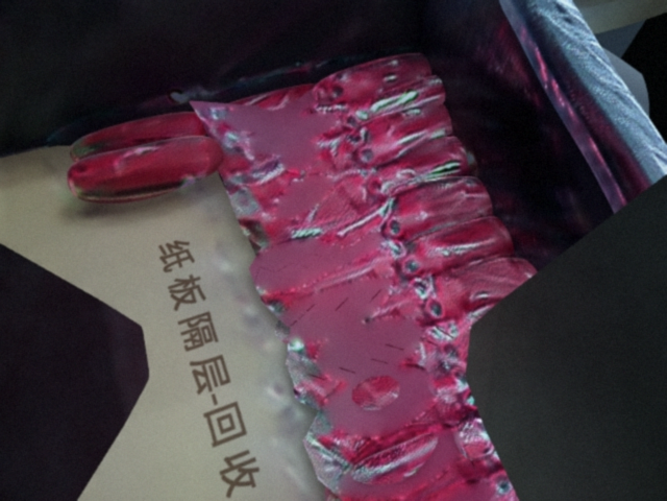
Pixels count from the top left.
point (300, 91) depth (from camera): 502 mm
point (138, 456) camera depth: 369 mm
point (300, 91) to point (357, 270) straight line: 192 mm
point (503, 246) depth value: 439 mm
